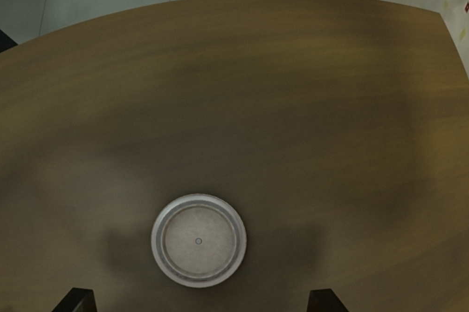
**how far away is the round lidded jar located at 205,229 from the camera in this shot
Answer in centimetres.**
Estimated at 17.2 centimetres.

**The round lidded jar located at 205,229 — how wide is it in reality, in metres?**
Best guess: 0.058 metres.

